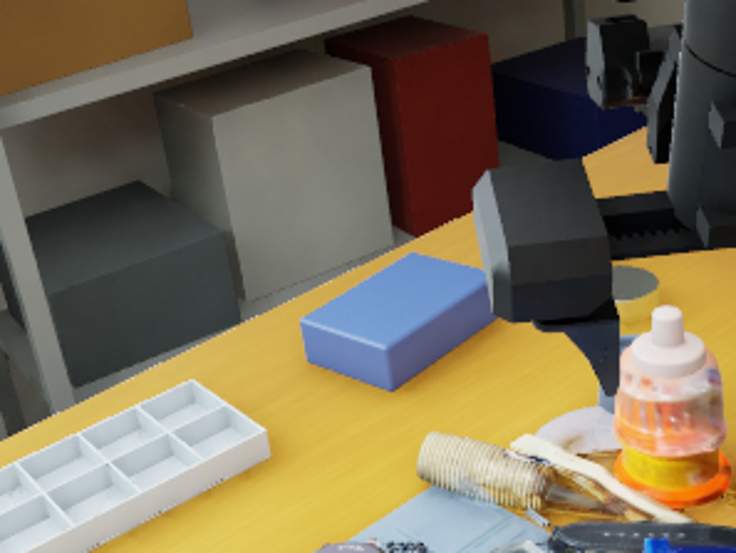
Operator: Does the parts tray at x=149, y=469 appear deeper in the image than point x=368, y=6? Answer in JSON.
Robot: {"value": false}
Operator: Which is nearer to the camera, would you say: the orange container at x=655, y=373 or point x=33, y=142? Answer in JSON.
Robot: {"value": "orange container at x=655, y=373"}
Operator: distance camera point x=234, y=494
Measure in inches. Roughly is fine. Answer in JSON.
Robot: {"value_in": 26}
